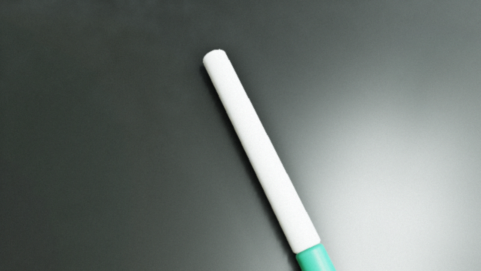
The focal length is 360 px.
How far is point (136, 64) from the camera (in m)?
0.237
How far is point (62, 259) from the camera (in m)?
0.189
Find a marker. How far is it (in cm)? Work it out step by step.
Position in the image: (290, 215)
Opposite edges: (254, 170), (278, 158)
Span in pixels = √((278 - 254)² + (170 - 158)²) = 27 px
Real span ≈ 1.5 cm
Distance = focal length · real span / span in pixels = 360 · 1.5 / 27 = 20.0 cm
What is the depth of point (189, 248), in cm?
19.3
